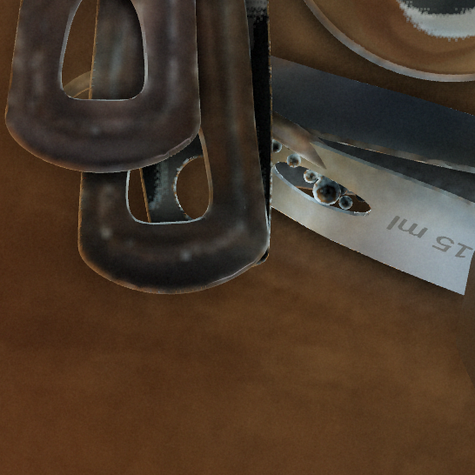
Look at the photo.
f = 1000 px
Q1. How far forward until the jaws are level with pixel (451, 223)?
A1. approximately 4.4 centimeters

Q2. Where does pixel (451, 223) sit laterally compared with the fingertips?
A2. right: 4.2 centimeters

